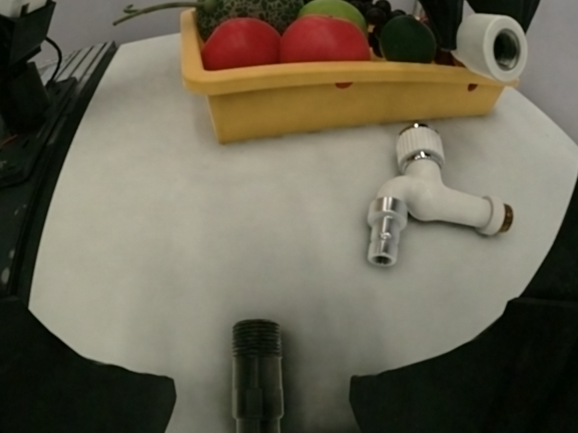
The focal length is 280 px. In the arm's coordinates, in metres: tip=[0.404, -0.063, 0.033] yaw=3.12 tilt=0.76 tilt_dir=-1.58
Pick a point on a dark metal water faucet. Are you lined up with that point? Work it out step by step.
Dark metal water faucet: at (258, 343)
Going straight down, the gripper lands at: (263, 381)
Offset right in the image: about -0.002 m
Offset up in the image: about 0.016 m
Image right, in the arm's axes = (cos(yaw), sin(yaw)) = (cos(3.12), sin(3.12)) = (-1.000, 0.022)
Image up, in the arm's axes = (-sin(yaw), cos(yaw)) = (-0.022, -1.000)
Move = offset right * image right + offset up * image up = -0.002 * (-1.000, 0.022) + 0.016 * (-0.022, -1.000) = (0.002, -0.016) m
Target = tip + move = (0.404, -0.063) + (0.002, -0.016) = (0.406, -0.079) m
Distance to move = sqrt(0.002^2 + (-0.016)^2) = 0.016 m
Lined up (within 0.02 m)? 0.016 < 0.02, so yes
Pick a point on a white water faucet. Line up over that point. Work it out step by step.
White water faucet: at (387, 209)
Going straight down, the gripper lands at: (263, 381)
Offset right in the image: about 0.067 m
Offset up in the image: about 0.080 m
Image right, in the arm's axes = (cos(yaw), sin(yaw)) = (cos(3.12), sin(3.12)) = (-1.000, 0.022)
Image up, in the arm's axes = (-sin(yaw), cos(yaw)) = (-0.022, -1.000)
Move = offset right * image right + offset up * image up = 0.067 * (-1.000, 0.022) + 0.080 * (-0.022, -1.000) = (-0.069, -0.079) m
Target = tip + move = (0.404, -0.063) + (-0.069, -0.079) = (0.335, -0.142) m
Distance to move = sqrt((-0.069)^2 + (-0.079)^2) = 0.105 m
Lined up to begin with (within 0.02 m)? 0.105 >= 0.02, so no
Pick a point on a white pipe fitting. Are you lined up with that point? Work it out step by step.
White pipe fitting: at (487, 42)
Going straight down, the gripper lands at: (263, 381)
Offset right in the image: about 0.113 m
Offset up in the image: about 0.110 m
Image right, in the arm's axes = (cos(yaw), sin(yaw)) = (cos(3.12), sin(3.12)) = (-1.000, 0.022)
Image up, in the arm's axes = (-sin(yaw), cos(yaw)) = (-0.022, -1.000)
Move = offset right * image right + offset up * image up = 0.113 * (-1.000, 0.022) + 0.110 * (-0.022, -1.000) = (-0.115, -0.108) m
Target = tip + move = (0.404, -0.063) + (-0.115, -0.108) = (0.289, -0.171) m
Distance to move = sqrt((-0.115)^2 + (-0.108)^2) = 0.158 m
Lined up (within 0.02 m)? 0.158 >= 0.02, so no
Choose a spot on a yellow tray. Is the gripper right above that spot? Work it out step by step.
Yellow tray: at (295, 88)
Going straight down, the gripper lands at: (263, 381)
Offset right in the image: about 0.024 m
Offset up in the image: about 0.171 m
Image right, in the arm's axes = (cos(yaw), sin(yaw)) = (cos(3.12), sin(3.12)) = (-1.000, 0.022)
Image up, in the arm's axes = (-sin(yaw), cos(yaw)) = (-0.022, -1.000)
Move = offset right * image right + offset up * image up = 0.024 * (-1.000, 0.022) + 0.171 * (-0.022, -1.000) = (-0.028, -0.170) m
Target = tip + move = (0.404, -0.063) + (-0.028, -0.170) = (0.376, -0.233) m
Distance to move = sqrt((-0.028)^2 + (-0.170)^2) = 0.172 m
Lined up (within 0.02 m)? 0.172 >= 0.02, so no
